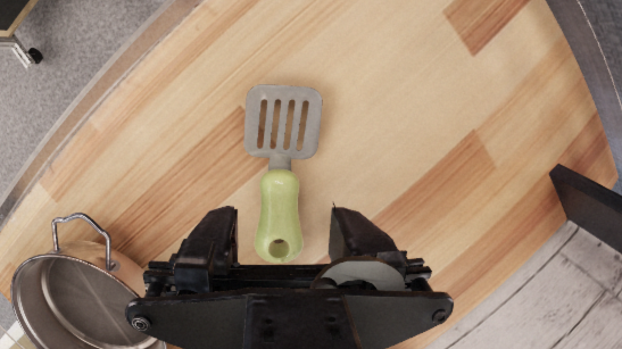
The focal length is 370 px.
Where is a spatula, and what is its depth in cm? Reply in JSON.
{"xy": [281, 189], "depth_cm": 16.5}
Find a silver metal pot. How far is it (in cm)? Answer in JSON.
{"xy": [56, 284], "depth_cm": 19.5}
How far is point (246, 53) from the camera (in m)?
0.168
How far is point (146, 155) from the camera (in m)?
0.178
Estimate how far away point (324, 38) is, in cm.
16.6
